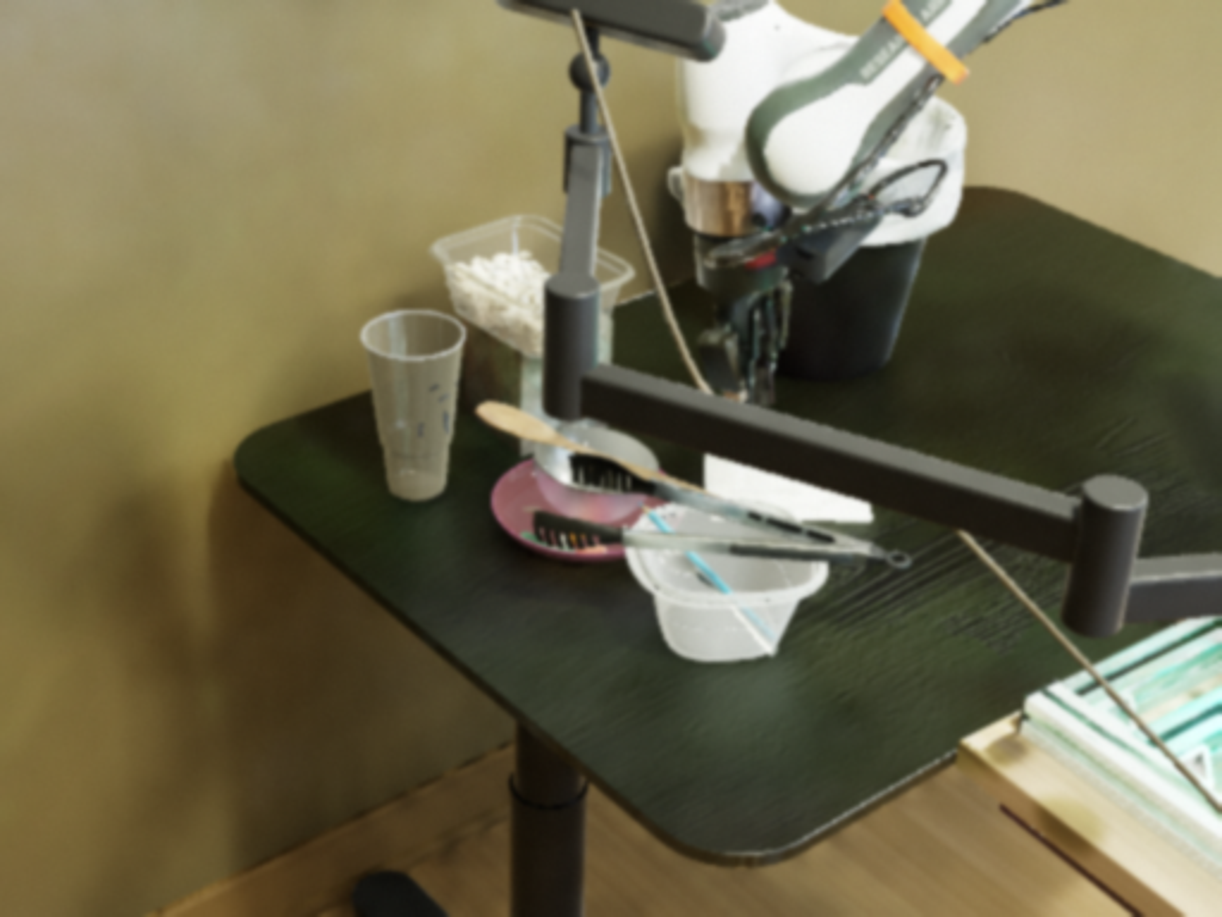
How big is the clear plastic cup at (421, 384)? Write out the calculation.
Actual size ~ 17.9 cm
Endpoints: (408, 310), (441, 489)
Size in the image = sqrt((441 - 408)**2 + (489 - 310)**2) = 182 px
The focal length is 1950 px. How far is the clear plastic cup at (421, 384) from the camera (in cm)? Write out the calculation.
Depth = focal length * actual size / size in the image = 1950 * 17.9 / 182 = 191.8 cm
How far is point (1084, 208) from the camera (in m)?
2.861
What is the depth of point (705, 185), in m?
1.559
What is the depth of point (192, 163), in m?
1.861
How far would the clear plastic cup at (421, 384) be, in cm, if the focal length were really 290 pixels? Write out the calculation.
Depth = focal length * actual size / size in the image = 290 * 17.9 / 182 = 28.5 cm
